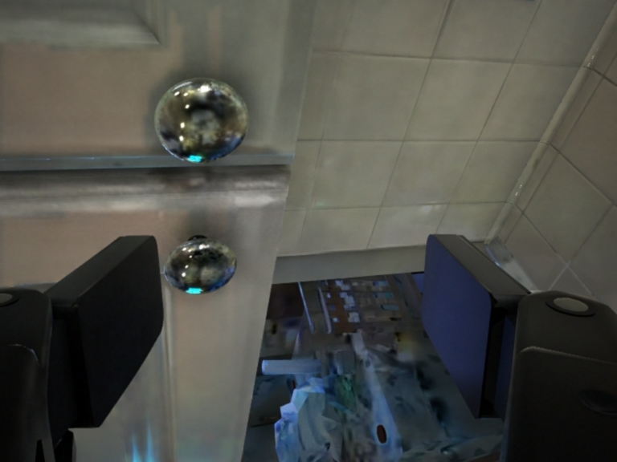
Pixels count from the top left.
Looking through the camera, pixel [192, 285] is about 23 cm away.
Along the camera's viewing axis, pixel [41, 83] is 17 cm out.
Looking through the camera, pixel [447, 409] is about 163 cm away.
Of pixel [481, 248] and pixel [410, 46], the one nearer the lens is pixel [410, 46].
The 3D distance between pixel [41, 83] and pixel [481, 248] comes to 78 cm.
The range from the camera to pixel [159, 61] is 18 cm.
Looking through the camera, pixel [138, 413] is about 35 cm away.
